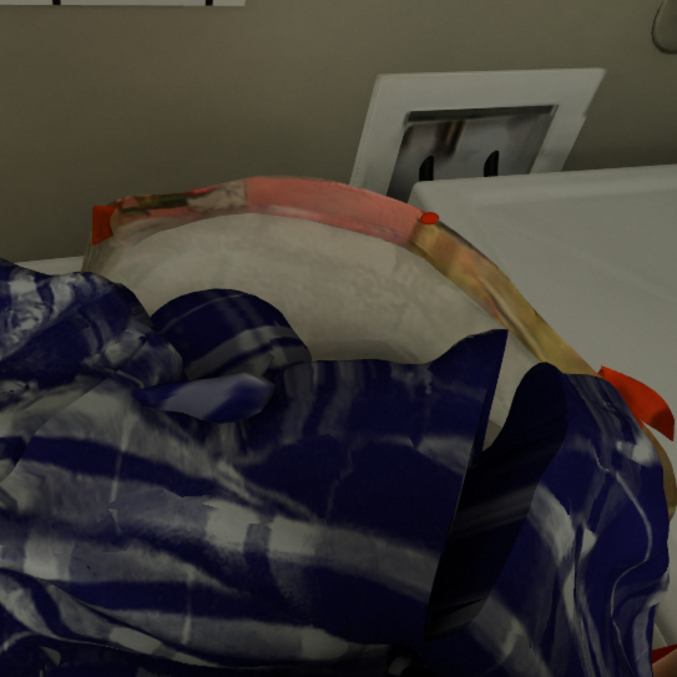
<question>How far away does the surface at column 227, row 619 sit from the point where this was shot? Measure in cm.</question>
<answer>15.3 cm</answer>
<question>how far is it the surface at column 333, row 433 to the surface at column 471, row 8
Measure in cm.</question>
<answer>69.1 cm</answer>
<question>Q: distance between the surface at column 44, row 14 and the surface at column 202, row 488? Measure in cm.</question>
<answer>58.0 cm</answer>
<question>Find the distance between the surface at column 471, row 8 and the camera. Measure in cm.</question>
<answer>76.5 cm</answer>
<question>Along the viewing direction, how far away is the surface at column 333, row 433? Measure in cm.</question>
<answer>17.9 cm</answer>
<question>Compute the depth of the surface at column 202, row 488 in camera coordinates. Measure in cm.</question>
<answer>16.5 cm</answer>
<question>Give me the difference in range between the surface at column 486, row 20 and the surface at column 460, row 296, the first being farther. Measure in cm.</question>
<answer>31.9 cm</answer>
